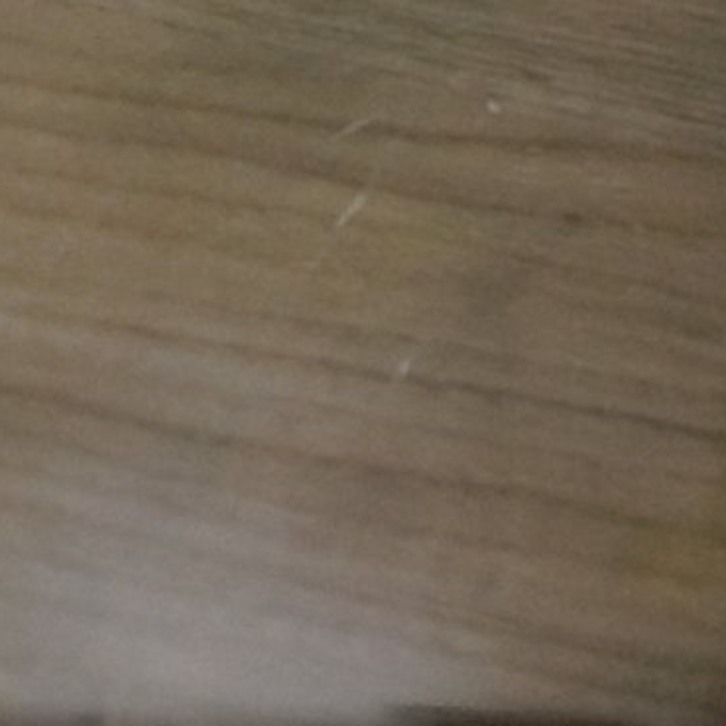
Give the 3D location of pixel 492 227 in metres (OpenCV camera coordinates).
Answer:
(0.021, -0.022, 0.123)

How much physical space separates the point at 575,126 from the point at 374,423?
2.37 inches

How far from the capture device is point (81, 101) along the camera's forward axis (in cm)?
13.8

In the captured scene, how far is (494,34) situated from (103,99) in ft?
0.223

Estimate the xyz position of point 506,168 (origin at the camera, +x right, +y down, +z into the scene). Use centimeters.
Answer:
(2.4, -3.2, 12.6)

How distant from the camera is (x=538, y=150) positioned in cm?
12.7

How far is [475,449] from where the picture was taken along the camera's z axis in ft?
0.371

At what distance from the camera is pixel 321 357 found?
0.393ft

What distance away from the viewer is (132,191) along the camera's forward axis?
132mm

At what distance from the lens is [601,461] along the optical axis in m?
0.110

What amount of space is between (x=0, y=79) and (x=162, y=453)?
2.87 inches

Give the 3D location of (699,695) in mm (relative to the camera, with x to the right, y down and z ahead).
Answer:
(44, 44, 100)

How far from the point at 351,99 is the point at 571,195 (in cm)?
4.1

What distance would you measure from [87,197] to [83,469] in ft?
0.144

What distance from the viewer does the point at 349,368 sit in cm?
11.9

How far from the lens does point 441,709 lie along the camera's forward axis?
10.3cm

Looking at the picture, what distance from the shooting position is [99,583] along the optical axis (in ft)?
0.372
